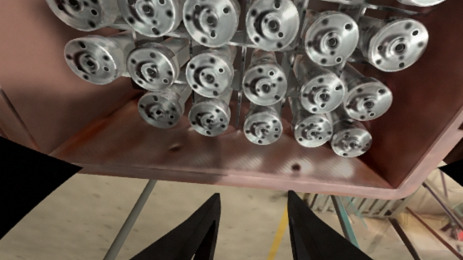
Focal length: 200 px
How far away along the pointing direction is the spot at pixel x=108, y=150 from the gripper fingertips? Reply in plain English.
The spot at pixel x=108, y=150 lies ahead of the gripper tips, along the gripper axis, by 5.4 cm.

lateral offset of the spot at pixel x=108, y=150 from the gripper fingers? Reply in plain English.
I need to move sideways to line up with the spot at pixel x=108, y=150, and the move is 12.7 cm to the left.

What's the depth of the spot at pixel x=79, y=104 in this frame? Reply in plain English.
The camera's distance to the spot at pixel x=79, y=104 comes out to 17.9 cm.

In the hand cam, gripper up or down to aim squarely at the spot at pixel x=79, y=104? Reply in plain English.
For the fingers to point right at the spot at pixel x=79, y=104, the wrist-cam view says move up.

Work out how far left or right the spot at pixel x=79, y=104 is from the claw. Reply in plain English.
The left-right offset of the spot at pixel x=79, y=104 with respect to the end effector is 16.0 cm to the left.

